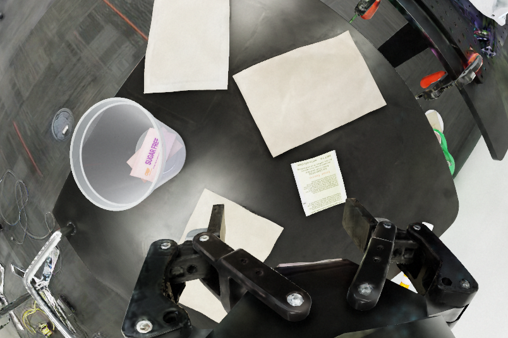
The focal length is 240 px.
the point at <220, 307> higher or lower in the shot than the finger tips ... Lower
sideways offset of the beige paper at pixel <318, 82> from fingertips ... Right: 62mm
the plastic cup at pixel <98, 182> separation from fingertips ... 169mm
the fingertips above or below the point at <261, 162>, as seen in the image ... Below
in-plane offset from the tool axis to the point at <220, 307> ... Left: 55mm; down: 191mm
